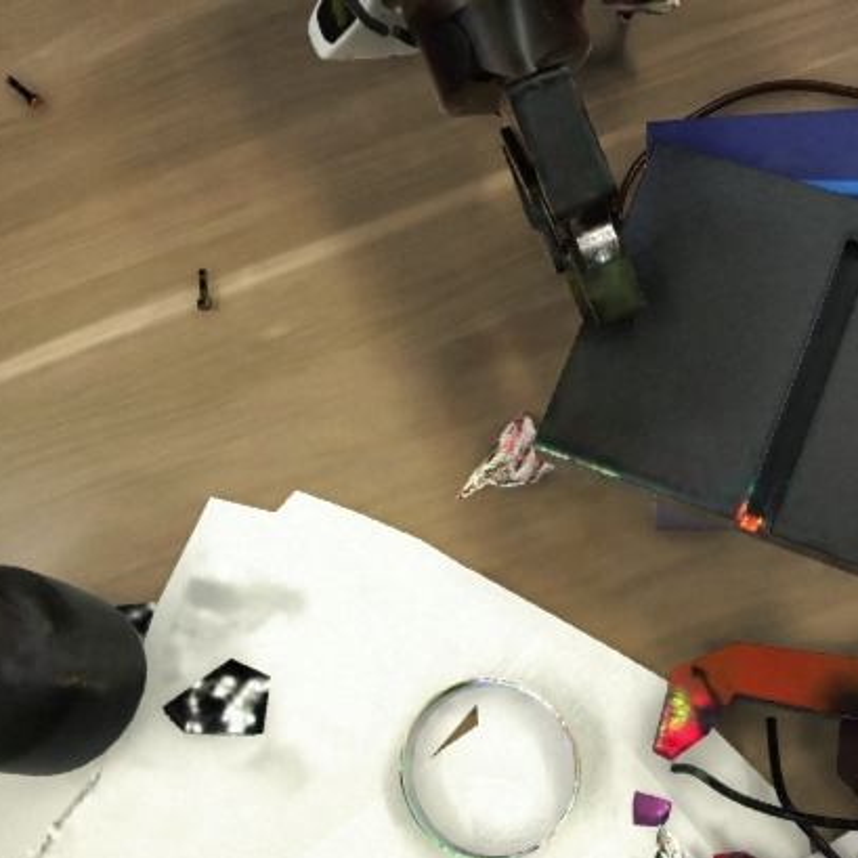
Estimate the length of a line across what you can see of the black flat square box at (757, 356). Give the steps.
Physical span: about 15.5 cm
Opposite edges: (699, 517), (820, 186)
Span in the image = sqrt((820 - 699)^2 + (517 - 186)^2) = 352 px
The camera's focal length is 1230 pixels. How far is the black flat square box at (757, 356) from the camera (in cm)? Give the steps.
Depth = focal length * physical span / span in the image = 1230 * 15.5 / 352 = 54.2 cm
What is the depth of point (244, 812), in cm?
60.1
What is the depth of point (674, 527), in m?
0.60
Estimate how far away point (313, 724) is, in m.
0.61
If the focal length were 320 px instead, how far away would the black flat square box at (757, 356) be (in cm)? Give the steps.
Depth = focal length * physical span / span in the image = 320 * 15.5 / 352 = 14.1 cm
